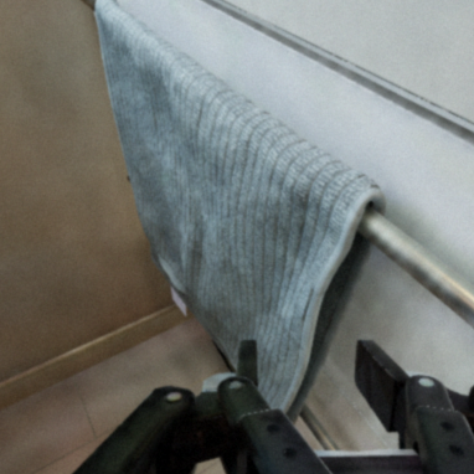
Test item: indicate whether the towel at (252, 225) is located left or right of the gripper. Left
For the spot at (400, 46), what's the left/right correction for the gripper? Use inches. Right: 1.5 inches
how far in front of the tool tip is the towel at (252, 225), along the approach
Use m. 0.090 meters
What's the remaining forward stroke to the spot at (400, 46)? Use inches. 0.6 inches
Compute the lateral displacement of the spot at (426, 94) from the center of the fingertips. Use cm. Right: 4.7 centimeters
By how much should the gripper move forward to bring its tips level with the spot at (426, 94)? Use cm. 0.8 centimeters
